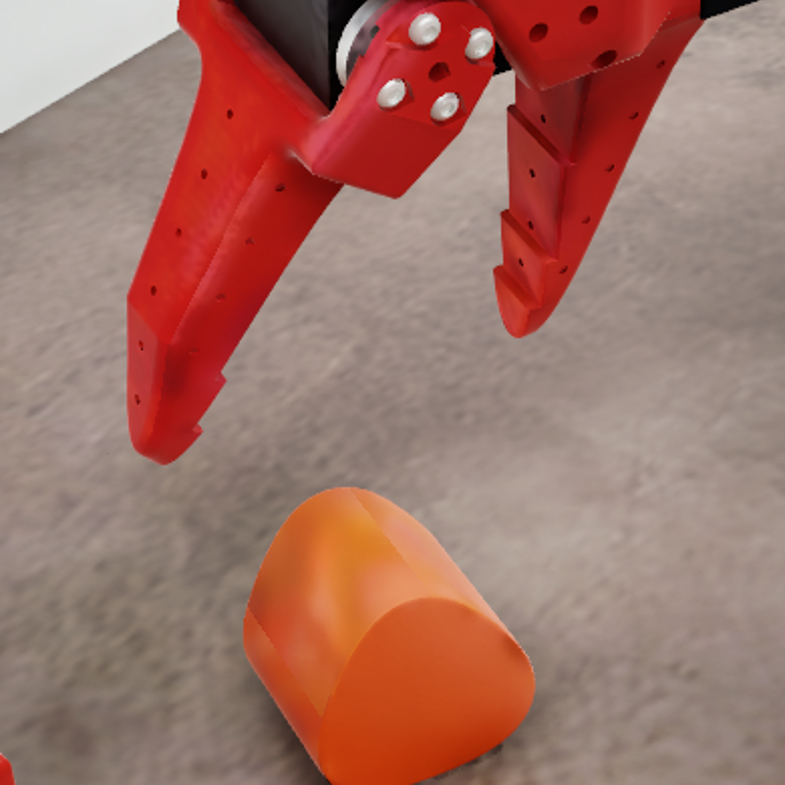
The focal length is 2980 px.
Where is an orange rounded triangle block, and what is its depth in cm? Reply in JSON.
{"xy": [349, 687], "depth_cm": 46.4}
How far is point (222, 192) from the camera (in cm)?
41.6
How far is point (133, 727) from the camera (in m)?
0.498
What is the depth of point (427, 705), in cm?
47.2
